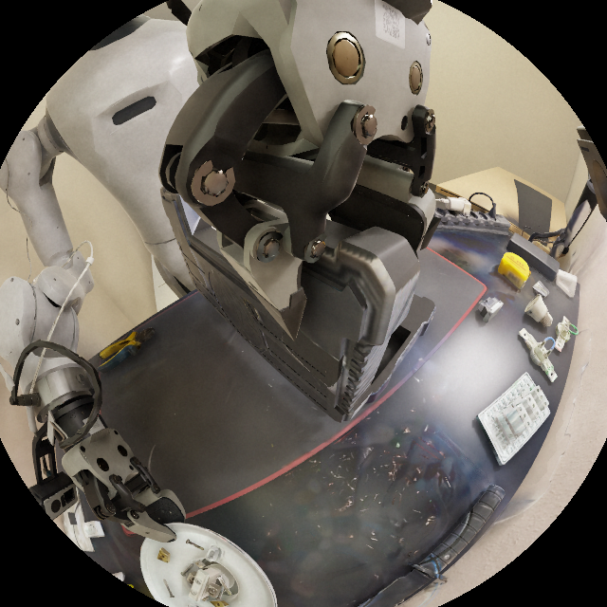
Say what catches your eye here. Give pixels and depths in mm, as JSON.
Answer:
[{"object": "yellow tape measure", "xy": [516, 267], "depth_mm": 299}, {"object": "black box", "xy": [521, 248], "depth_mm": 346}]

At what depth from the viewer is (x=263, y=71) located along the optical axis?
2.5 cm

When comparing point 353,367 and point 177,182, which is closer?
point 177,182

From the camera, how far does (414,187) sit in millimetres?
78

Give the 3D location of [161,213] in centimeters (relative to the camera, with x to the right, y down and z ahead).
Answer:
(-26.6, -16.8, 35.0)

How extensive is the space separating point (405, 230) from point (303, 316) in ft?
0.222

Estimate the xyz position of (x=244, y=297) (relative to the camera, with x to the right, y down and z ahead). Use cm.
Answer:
(-4.7, -0.5, 17.7)

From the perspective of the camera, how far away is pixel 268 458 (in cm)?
21.2

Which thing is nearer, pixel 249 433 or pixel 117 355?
pixel 249 433

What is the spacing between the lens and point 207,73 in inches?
1.28

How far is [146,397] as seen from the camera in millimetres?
273

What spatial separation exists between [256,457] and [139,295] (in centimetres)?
164.0

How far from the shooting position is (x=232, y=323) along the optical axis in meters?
0.267

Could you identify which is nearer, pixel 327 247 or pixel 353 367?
pixel 327 247

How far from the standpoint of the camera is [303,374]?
6.93 inches

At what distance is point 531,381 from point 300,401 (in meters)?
0.332

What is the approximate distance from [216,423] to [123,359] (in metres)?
0.236

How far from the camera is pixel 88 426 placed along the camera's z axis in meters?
0.086
